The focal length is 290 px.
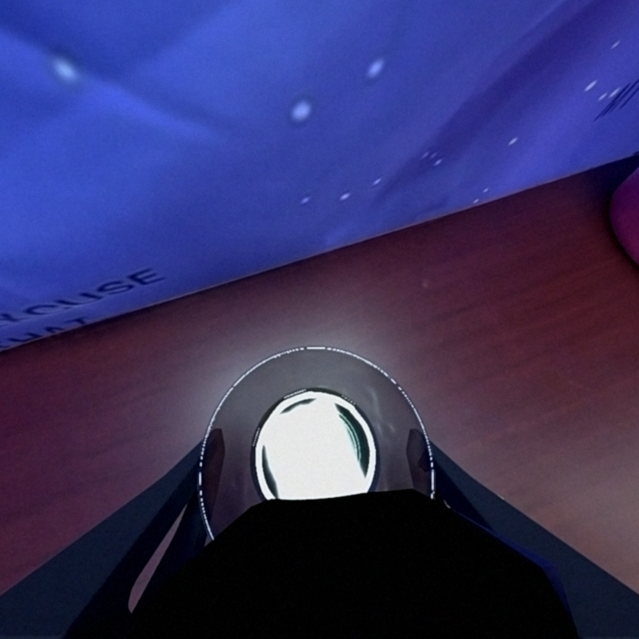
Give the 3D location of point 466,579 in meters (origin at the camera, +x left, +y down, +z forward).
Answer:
(-0.008, 0.014, 0.016)

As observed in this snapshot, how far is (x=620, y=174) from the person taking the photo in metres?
0.30

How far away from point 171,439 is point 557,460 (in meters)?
0.25

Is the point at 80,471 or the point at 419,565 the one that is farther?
the point at 80,471

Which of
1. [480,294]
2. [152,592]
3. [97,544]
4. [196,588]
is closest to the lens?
[196,588]

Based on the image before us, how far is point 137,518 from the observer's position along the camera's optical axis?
0.238ft

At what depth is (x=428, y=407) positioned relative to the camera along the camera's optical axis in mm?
206

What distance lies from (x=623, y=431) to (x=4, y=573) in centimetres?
39.3

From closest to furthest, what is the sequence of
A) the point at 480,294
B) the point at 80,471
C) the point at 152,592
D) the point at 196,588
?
the point at 196,588
the point at 152,592
the point at 80,471
the point at 480,294

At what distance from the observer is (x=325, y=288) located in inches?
9.38

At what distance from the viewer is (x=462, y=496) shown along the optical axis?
8.4 cm

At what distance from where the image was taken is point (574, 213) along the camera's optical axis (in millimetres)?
276

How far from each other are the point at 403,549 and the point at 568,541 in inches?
9.72

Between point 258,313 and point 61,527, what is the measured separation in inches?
6.94

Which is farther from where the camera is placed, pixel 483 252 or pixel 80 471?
pixel 483 252

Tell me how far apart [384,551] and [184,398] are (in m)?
0.21

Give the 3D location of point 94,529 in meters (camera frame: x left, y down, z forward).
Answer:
(0.054, 0.050, 0.069)

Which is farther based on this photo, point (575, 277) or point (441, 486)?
point (575, 277)

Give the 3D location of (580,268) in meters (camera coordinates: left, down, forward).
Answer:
(-0.222, -0.045, 0.253)

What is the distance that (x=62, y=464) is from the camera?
0.18 m

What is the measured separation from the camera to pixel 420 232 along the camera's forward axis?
0.26 metres

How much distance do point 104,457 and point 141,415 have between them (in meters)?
0.03

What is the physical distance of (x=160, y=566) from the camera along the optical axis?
9.5 centimetres
